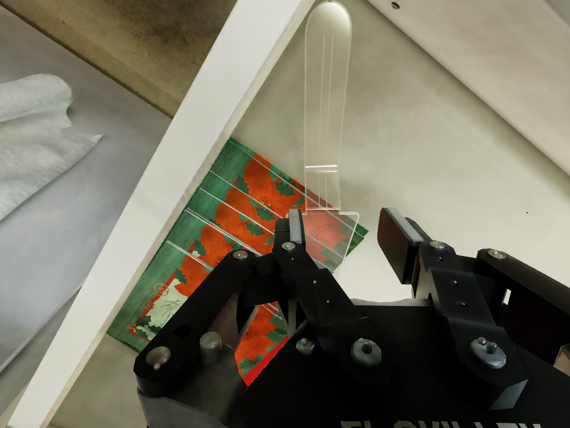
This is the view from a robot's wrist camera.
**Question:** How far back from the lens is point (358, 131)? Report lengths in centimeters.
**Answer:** Roughly 21.3 centimeters from the viewpoint.

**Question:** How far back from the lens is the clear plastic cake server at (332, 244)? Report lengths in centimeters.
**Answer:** Roughly 23.1 centimeters from the viewpoint.

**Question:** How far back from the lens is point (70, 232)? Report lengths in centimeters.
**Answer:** Roughly 33.3 centimeters from the viewpoint.

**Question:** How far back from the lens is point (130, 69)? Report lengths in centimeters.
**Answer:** Roughly 86.5 centimeters from the viewpoint.

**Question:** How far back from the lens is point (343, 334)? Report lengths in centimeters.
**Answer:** Roughly 7.4 centimeters from the viewpoint.

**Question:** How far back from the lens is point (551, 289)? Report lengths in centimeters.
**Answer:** Roughly 10.2 centimeters from the viewpoint.

